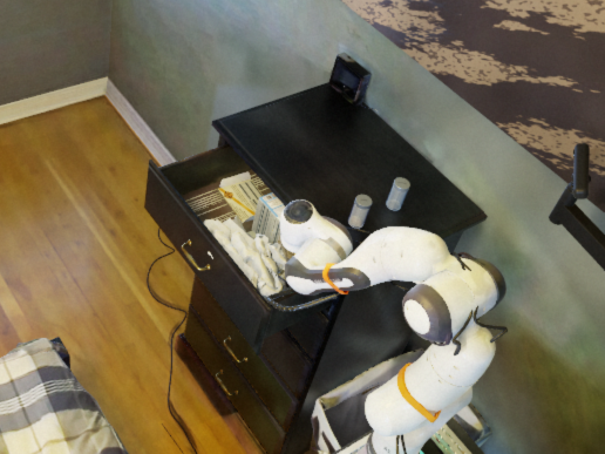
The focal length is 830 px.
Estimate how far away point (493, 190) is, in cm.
230.8
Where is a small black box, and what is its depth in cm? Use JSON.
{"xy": [345, 76], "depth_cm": 260.5}
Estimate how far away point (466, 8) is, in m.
2.141
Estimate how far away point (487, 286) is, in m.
1.587
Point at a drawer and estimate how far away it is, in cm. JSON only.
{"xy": [271, 441], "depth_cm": 282.4}
